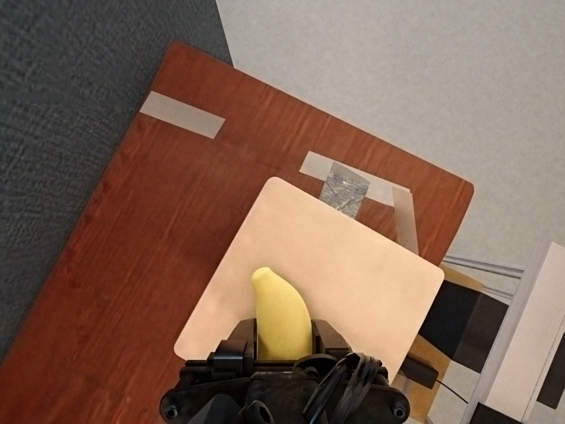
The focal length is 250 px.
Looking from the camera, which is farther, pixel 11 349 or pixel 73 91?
pixel 11 349

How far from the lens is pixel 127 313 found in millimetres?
280

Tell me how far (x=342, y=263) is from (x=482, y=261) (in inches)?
19.88

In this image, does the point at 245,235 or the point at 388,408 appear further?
the point at 245,235

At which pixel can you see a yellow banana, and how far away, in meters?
[292,332], 0.138 meters

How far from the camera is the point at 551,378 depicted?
1.757 ft

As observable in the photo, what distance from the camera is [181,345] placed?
18.2 cm

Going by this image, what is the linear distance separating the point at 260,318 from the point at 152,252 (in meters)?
0.194

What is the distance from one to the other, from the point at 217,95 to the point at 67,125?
0.147m

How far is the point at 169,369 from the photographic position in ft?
0.912

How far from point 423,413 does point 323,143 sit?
3.269ft

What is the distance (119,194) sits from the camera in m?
0.285

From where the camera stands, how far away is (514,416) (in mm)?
279

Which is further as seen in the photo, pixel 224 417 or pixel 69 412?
pixel 69 412

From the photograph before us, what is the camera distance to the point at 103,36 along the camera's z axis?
220 millimetres

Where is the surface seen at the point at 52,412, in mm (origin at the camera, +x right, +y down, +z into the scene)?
(-250, 218, 273)

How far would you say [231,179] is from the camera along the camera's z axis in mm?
289

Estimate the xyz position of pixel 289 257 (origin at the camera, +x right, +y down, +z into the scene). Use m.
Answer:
(0.005, 0.034, 0.186)
